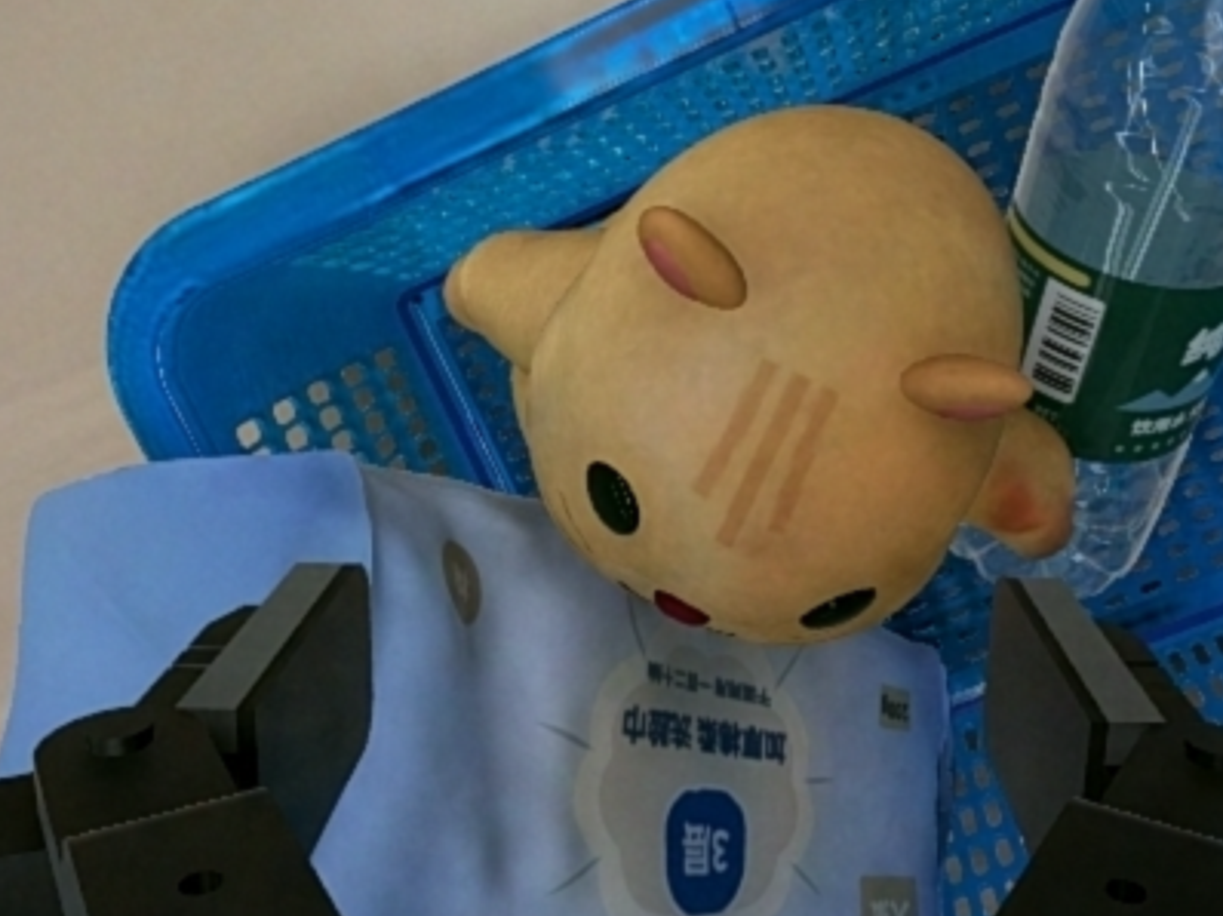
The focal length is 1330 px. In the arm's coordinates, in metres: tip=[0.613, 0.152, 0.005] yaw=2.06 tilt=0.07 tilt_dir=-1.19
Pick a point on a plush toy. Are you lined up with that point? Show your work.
Plush toy: at (723, 428)
Where the gripper would land: (719, 474)
Offset right in the picture ≈ 0.000 m
Offset up in the picture ≈ 0.008 m
Picture right, in the arm's axes = (cos(yaw), sin(yaw)) = (cos(2.06), sin(2.06)) = (-0.470, 0.883)
Picture up, in the arm's axes = (-sin(yaw), cos(yaw)) = (-0.883, -0.470)
Move = offset right × picture right + offset up × picture up = 0.000 × (-0.470, 0.883) + 0.008 × (-0.883, -0.470) = (-0.007, -0.004) m
Goal = tip + move = (0.613, 0.152) + (-0.007, -0.004) = (0.606, 0.148) m
Distance to move = √((-0.007)² + (-0.004)²) = 0.008 m
Lined up (within 0.02 m)? 0.008 < 0.02, so yes
